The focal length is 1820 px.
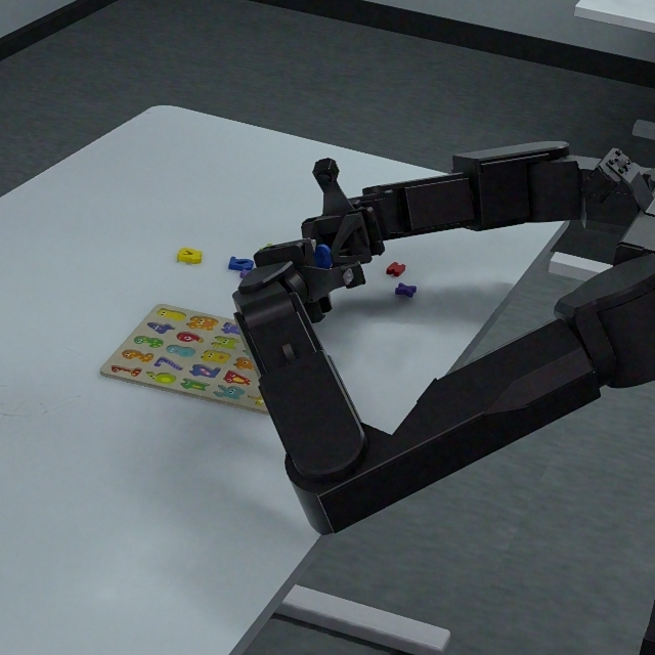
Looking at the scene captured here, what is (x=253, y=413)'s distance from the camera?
2.21m

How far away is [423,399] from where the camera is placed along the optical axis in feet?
6.30

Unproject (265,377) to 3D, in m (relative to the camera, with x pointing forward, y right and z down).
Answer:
(1.970, -0.067, 0.054)

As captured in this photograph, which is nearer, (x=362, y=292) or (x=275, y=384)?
(x=275, y=384)

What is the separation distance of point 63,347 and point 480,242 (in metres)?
0.77

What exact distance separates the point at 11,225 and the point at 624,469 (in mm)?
1719

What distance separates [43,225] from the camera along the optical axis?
2.64 metres

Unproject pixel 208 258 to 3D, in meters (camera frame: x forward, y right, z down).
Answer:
(2.609, -0.171, -0.099)

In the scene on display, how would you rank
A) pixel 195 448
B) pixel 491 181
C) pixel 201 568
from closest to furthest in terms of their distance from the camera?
1. pixel 201 568
2. pixel 195 448
3. pixel 491 181

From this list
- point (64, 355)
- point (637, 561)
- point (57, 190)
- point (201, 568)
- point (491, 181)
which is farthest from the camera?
point (637, 561)

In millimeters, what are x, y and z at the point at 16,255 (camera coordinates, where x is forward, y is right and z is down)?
(2536, -433, -101)

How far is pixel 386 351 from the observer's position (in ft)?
7.90

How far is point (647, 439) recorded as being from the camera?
4.01 m

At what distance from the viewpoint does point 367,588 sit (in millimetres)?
3339

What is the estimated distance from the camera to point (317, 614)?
319.9 cm

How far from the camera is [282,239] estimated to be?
2.71 meters

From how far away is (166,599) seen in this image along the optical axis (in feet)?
6.00

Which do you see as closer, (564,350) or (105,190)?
(564,350)

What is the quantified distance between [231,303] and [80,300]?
0.677 ft

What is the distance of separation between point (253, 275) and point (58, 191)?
2.225 feet

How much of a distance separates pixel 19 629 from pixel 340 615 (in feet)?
4.91

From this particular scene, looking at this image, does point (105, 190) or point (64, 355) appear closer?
point (64, 355)

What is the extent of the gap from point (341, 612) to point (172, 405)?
1.11 meters
